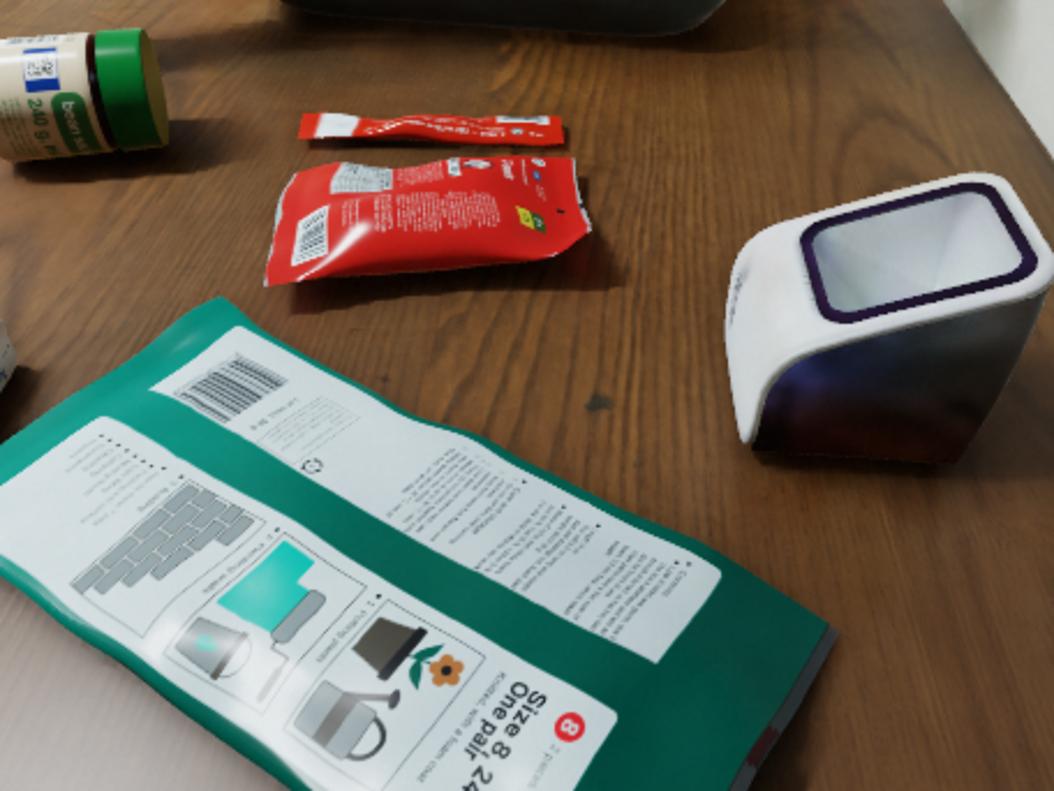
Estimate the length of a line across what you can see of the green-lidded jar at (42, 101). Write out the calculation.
True span ≈ 6.3 cm
Opposite edges: (35, 37), (49, 157)
Span in pixels = √((49 − 35)² + (157 − 37)²) = 121 px
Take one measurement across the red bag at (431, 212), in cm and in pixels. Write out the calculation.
True span ≈ 15.6 cm
Opposite edges: (275, 226), (579, 199)
Span in pixels = √((579 − 275)² + (226 − 199)²) = 305 px
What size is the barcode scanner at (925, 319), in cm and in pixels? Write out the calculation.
True span ≈ 12.8 cm
Opposite edges: (725, 319), (1037, 319)
Span in pixels = 1037 − 725 = 312 px
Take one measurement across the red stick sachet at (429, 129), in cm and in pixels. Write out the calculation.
True span ≈ 15.2 cm
Opposite edges: (300, 128), (561, 131)
Span in pixels = √((561 − 300)² + (131 − 128)²) = 261 px
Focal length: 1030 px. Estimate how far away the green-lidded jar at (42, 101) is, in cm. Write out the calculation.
Distance = focal length × true span / span in pixels = 1030 × 6.3 / 121 = 53.6 cm
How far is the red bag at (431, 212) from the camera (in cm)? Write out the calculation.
Distance = focal length × true span / span in pixels = 1030 × 15.6 / 305 = 52.7 cm
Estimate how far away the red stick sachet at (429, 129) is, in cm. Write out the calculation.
Distance = focal length × true span / span in pixels = 1030 × 15.2 / 261 = 60.0 cm
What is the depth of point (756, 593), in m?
0.354
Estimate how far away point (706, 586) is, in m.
0.350
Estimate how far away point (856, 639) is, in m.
0.351
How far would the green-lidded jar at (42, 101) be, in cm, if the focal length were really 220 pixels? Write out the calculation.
Distance = focal length × true span / span in pixels = 220 × 6.3 / 121 = 11.5 cm
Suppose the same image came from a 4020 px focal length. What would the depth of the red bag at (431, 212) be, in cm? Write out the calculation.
Distance = focal length × true span / span in pixels = 4020 × 15.6 / 305 = 205.6 cm
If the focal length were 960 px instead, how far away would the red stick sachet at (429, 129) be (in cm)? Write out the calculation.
Distance = focal length × true span / span in pixels = 960 × 15.2 / 261 = 55.9 cm
